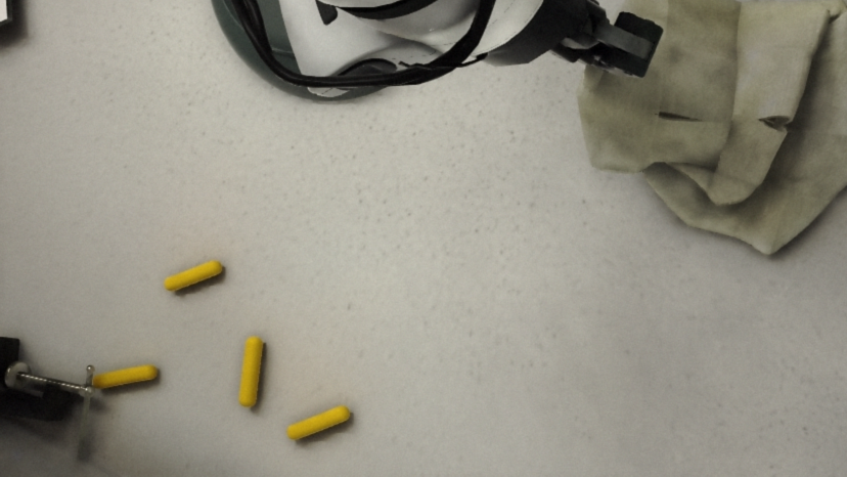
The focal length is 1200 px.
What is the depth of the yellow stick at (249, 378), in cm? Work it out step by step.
Actual size ≈ 5.1 cm
Endpoints: (246, 407), (254, 336)
Size in pixels = √((254 − 246)² + (407 − 336)²) = 71 px
Distance from the camera = focal length × actual size / size in pixels = 1200 × 5.1 / 71 = 86.2 cm
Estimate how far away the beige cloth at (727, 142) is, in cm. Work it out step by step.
Actual size ≈ 14.5 cm
Endpoints: (720, 234), (738, 1)
Size in pixels = √((738 − 720)² + (234 − 1)²) = 234 px
Distance from the camera = focal length × actual size / size in pixels = 1200 × 14.5 / 234 = 74.4 cm
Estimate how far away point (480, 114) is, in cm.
84.0
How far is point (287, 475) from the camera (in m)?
0.87
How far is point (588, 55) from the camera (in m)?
0.65
